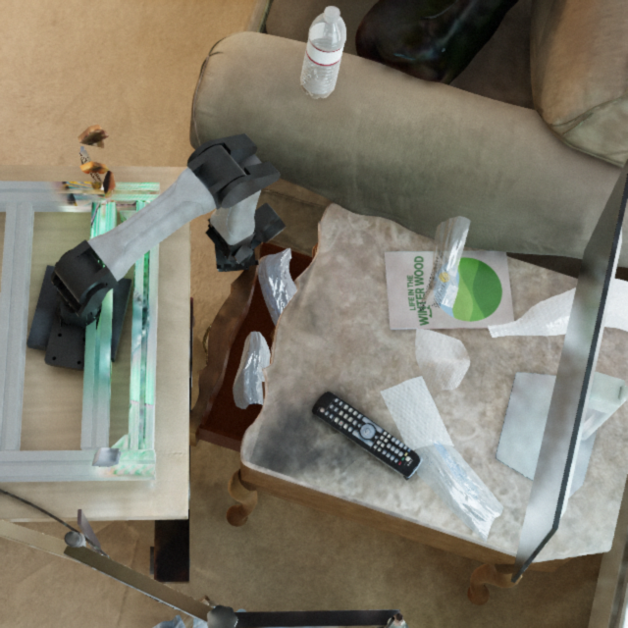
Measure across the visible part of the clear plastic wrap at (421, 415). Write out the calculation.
Real size ≈ 8.0 cm
Opposite edges: (397, 427), (437, 409)
Apparent size = √((437 − 397)² + (427 − 409)²) = 44 px
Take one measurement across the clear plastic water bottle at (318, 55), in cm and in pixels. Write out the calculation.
Real size ≈ 6.3 cm
Opposite edges: (305, 52), (340, 60)
Apparent size = √((340 − 305)² + (60 − 52)²) = 36 px
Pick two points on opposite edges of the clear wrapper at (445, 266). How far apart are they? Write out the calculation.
Real size ≈ 16.5 cm
Opposite edges: (437, 305), (456, 217)
Apparent size = √((456 − 437)² + (305 − 217)²) = 90 px
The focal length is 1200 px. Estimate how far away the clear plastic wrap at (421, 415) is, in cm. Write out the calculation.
Distance = focal length × real size ÷ apparent size = 1200 × 8.0 ÷ 44 = 218.2 cm
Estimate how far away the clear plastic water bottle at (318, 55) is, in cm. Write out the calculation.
Distance = focal length × real size ÷ apparent size = 1200 × 6.3 ÷ 36 = 210.0 cm
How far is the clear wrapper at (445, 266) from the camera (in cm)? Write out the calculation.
Distance = focal length × real size ÷ apparent size = 1200 × 16.5 ÷ 90 = 220.0 cm
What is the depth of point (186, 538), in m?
2.424
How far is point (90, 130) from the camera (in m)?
2.026
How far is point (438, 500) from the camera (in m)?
2.055
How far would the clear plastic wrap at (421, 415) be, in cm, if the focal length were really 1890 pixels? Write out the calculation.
Distance = focal length × real size ÷ apparent size = 1890 × 8.0 ÷ 44 = 343.6 cm
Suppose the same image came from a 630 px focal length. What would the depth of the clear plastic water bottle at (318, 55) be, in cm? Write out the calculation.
Distance = focal length × real size ÷ apparent size = 630 × 6.3 ÷ 36 = 110.2 cm
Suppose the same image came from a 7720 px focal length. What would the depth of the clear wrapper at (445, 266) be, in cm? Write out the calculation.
Distance = focal length × real size ÷ apparent size = 7720 × 16.5 ÷ 90 = 1415.3 cm
